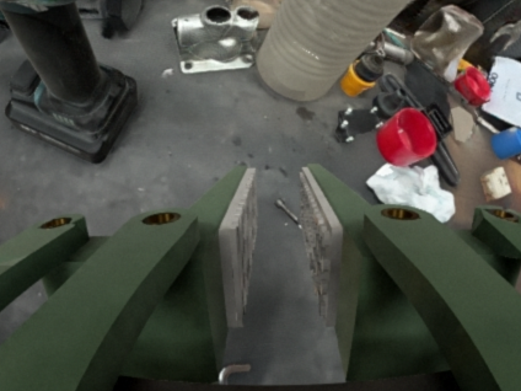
Operator: Would the gripper have to move left or right to meet the silver metal casting at (x=216, y=37)? Return JSON.
Robot: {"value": "left"}
Operator: What lateral offset do the fingertips have to make up to be aligned with the black cover plate at (x=363, y=121)? (in m) Round it. Return JSON. Count left as positive.
Robot: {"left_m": -0.09}
Operator: Tell me how much farther the gripper must advance to line up with the blue cap at (x=503, y=148). (in m) Round it. Return JSON.
Robot: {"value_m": 0.28}
Operator: Forward distance along the tool axis, fingertips to the spot at (x=275, y=162)? (in m) Round it. Return JSON.
Robot: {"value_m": 0.17}
